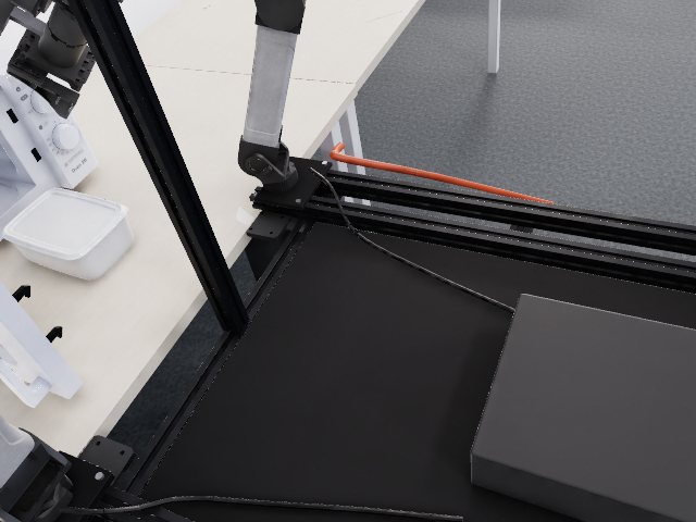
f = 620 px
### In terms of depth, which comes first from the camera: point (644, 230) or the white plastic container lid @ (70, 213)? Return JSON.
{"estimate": "point (644, 230)"}

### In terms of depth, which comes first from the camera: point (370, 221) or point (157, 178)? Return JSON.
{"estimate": "point (157, 178)"}

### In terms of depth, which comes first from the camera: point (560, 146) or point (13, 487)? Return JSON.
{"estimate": "point (13, 487)"}

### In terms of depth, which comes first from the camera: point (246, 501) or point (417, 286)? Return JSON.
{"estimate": "point (246, 501)"}

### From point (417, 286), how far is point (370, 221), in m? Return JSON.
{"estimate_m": 0.146}

